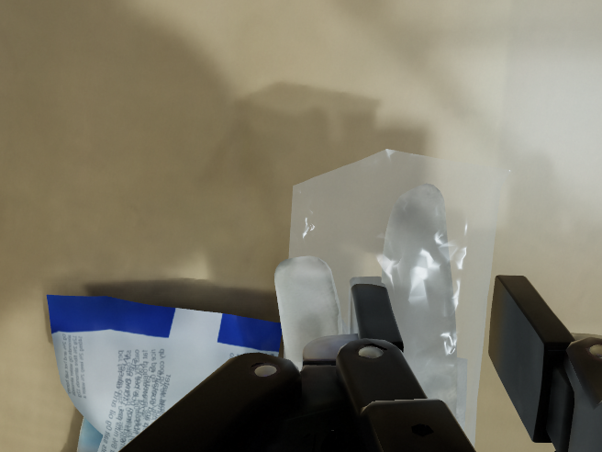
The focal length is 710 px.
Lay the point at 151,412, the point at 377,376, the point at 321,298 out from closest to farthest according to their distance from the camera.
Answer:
1. the point at 377,376
2. the point at 321,298
3. the point at 151,412

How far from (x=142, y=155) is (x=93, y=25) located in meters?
0.038

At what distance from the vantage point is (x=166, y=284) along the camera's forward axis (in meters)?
0.221

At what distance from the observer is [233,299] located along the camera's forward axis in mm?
223

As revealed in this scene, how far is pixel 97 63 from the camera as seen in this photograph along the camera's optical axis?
0.200 m

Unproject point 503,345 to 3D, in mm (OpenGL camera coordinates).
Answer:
(45, -27, -159)

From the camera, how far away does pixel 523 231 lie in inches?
8.57

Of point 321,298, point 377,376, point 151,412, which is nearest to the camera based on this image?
point 377,376

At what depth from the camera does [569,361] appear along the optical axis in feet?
0.408

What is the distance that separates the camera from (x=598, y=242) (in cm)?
21.9

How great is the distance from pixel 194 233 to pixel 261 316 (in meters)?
0.034

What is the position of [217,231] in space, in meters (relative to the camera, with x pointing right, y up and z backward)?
(-0.026, -0.002, -0.216)

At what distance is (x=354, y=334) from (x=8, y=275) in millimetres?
127

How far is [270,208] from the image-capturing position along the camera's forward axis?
21.4 cm

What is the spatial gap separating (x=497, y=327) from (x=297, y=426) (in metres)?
0.067

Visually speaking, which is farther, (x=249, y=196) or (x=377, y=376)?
(x=249, y=196)

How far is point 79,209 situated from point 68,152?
1.7 centimetres

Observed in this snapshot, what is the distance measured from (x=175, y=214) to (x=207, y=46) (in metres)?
0.050

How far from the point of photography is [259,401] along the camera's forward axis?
110mm

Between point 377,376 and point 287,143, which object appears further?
point 287,143

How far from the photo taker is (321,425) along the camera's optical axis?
11.8cm

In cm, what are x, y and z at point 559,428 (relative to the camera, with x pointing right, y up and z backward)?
(4.7, -3.7, -12.9)
